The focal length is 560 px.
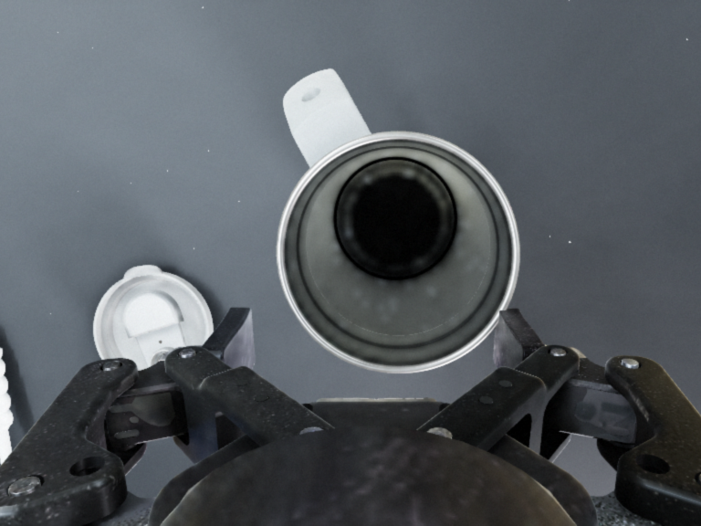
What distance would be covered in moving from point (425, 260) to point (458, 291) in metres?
0.144

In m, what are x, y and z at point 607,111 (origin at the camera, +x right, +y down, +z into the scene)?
(0.187, -0.110, 0.397)

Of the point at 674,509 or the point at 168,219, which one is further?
the point at 168,219

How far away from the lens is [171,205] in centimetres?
42.9

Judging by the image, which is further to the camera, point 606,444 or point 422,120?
point 422,120

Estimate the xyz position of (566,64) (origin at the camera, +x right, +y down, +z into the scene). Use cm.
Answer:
(15.5, -14.3, 39.5)

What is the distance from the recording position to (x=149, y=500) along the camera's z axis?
0.112 m

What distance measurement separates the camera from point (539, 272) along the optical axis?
1.365 ft

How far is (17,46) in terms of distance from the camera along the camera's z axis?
0.421 metres

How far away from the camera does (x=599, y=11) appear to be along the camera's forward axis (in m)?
0.388

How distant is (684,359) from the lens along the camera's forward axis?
1.369 feet

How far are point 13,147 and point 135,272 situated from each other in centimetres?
13.1

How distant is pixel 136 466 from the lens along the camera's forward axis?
46.0cm

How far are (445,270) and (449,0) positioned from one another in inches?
7.60

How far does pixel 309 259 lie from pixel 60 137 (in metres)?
0.283

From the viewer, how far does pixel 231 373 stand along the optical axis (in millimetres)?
136

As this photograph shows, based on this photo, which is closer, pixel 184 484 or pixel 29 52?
pixel 184 484

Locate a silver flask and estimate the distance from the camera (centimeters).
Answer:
(405, 280), 41.5 centimeters
